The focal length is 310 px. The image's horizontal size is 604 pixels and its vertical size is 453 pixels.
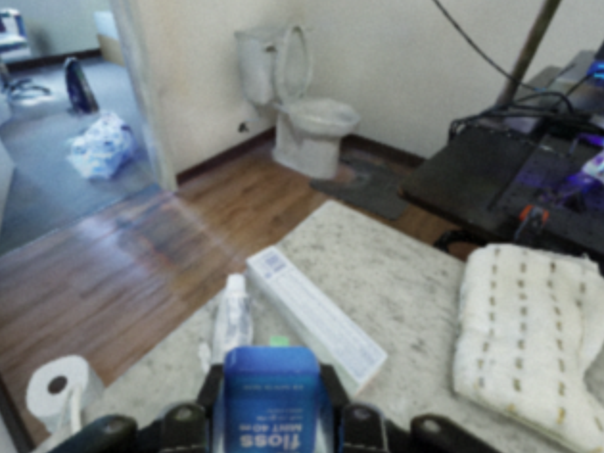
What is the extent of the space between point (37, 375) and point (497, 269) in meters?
0.935

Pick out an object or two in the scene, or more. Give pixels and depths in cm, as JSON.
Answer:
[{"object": "white toothpaste box", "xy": [334, 333], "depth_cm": 25.5}, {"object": "cream patterned towel", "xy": [499, 359], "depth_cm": 25.2}, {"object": "small blue box", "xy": [259, 382], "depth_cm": 12.6}, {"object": "toilet mat", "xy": [386, 200], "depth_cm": 187.8}]

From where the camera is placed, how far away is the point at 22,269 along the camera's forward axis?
125.4 cm

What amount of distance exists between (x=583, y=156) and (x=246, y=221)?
130.5 cm

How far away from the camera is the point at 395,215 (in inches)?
70.07

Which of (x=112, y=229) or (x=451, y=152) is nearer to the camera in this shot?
(x=451, y=152)

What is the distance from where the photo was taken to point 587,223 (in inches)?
19.82

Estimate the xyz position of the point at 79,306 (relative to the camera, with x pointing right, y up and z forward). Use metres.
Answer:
(-0.915, -0.318, 1.169)

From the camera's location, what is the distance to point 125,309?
118.3 cm

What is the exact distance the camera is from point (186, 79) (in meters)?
1.495

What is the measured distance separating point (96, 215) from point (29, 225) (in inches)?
12.66

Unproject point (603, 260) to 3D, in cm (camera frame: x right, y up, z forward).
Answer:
(39.2, -4.1, 46.1)

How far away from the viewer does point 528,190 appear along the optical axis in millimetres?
557

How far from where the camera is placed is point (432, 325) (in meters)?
0.307

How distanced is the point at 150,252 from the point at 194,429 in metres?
1.505

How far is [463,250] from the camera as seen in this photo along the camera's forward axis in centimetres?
164.6

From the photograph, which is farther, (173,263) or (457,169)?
(173,263)

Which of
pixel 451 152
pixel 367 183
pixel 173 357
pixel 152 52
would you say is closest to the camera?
pixel 173 357
